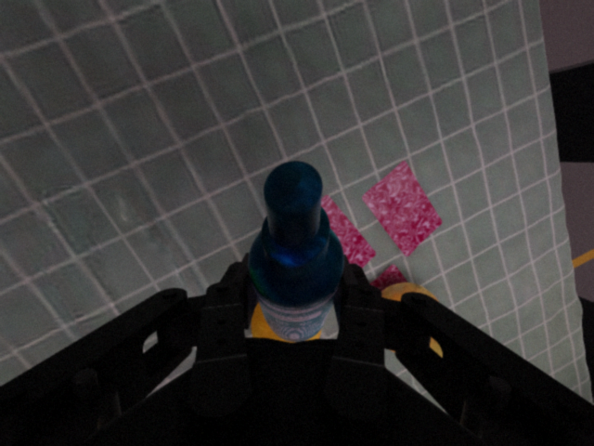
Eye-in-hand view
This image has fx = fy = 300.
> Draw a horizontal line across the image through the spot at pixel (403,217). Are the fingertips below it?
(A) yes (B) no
(A) yes
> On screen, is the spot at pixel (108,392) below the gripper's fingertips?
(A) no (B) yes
(B) yes
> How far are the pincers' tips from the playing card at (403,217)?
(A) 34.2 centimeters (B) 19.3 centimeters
(B) 19.3 centimeters
